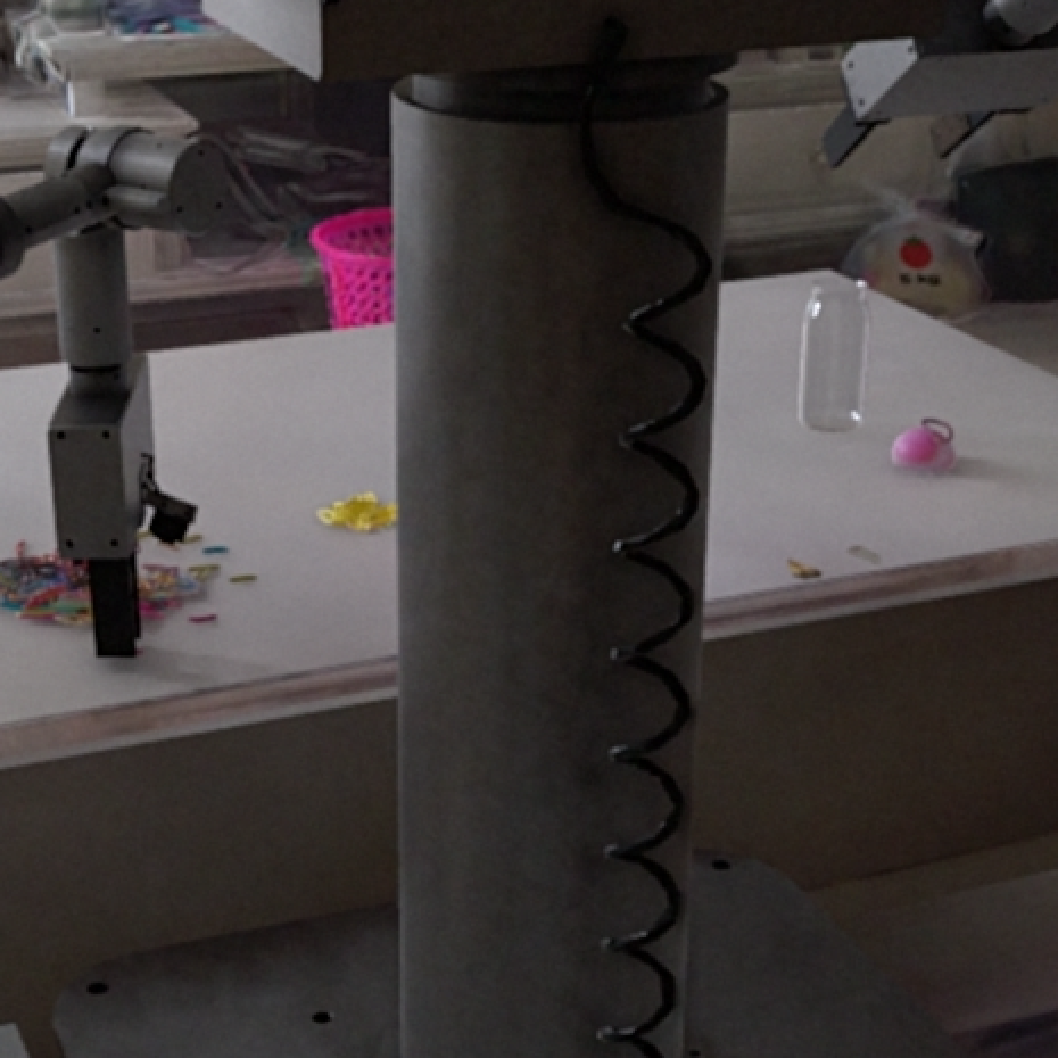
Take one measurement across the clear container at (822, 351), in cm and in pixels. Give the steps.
Real size ≈ 12.4 cm
Edges: (828, 431), (840, 277)
Size in pixels = √((840 − 828)² + (431 − 277)²) = 154 px
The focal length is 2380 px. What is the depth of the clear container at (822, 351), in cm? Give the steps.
Depth = focal length × real size / size in pixels = 2380 × 12.4 / 154 = 191.6 cm
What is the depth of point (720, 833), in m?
1.749
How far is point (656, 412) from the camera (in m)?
1.104
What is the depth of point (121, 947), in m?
1.580
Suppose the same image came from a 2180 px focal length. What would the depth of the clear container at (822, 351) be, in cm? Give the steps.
Depth = focal length × real size / size in pixels = 2180 × 12.4 / 154 = 175.5 cm
